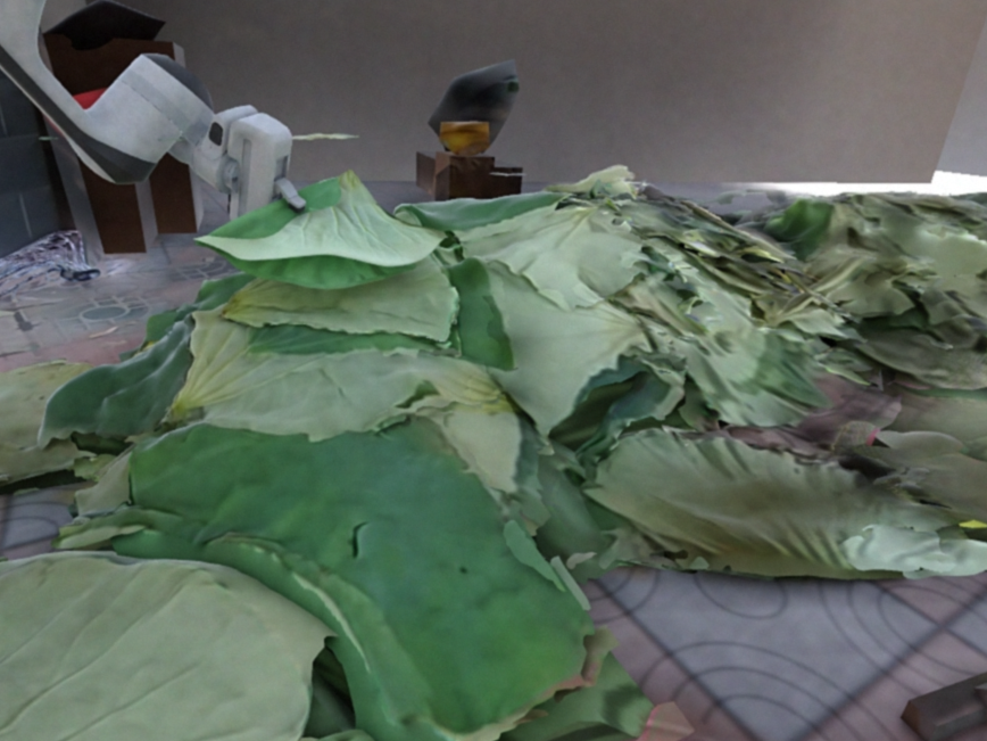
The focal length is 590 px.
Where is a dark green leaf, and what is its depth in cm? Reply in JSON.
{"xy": [434, 637], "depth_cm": 49.6}
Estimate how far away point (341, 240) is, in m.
0.826
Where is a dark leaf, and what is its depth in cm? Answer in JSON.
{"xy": [113, 403], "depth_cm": 77.7}
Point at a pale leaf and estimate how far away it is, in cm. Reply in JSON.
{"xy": [673, 505], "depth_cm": 77.9}
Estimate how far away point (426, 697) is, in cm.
46.7
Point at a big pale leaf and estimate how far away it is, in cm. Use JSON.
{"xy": [59, 675], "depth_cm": 42.6}
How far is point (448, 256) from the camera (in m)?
0.964
